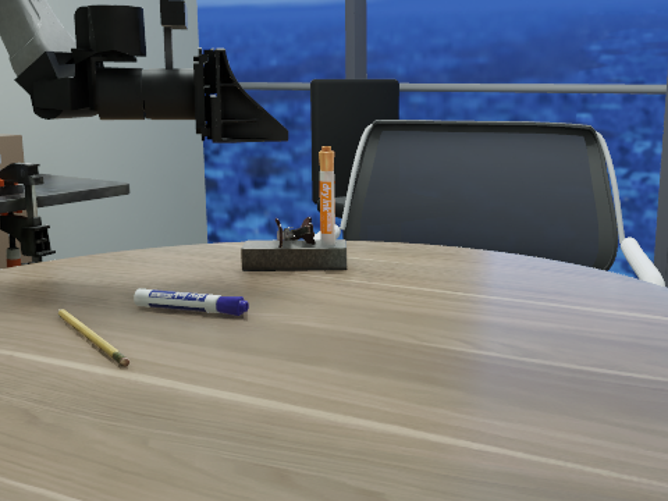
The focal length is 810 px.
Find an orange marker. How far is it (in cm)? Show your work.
Position in the image: (329, 233)
Opposite edges: (327, 171), (327, 244)
Span in pixels = 244 - 171 = 73 px
Physical span ~ 8.9 cm
Depth = focal length * physical span / span in pixels = 810 * 8.9 / 73 = 98.8 cm
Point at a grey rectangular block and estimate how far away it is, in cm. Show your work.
Position in the image: (267, 253)
Opposite edges: (240, 255), (346, 255)
Span in pixels = 346 - 240 = 106 px
Physical span ~ 12.6 cm
Depth = focal length * physical span / span in pixels = 810 * 12.6 / 106 = 96.3 cm
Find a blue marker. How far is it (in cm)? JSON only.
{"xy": [201, 305], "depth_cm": 78.6}
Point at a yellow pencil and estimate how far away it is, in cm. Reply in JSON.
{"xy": [68, 317], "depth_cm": 75.3}
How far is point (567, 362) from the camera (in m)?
0.657
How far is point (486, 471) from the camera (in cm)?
47.4
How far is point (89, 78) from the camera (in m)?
0.879
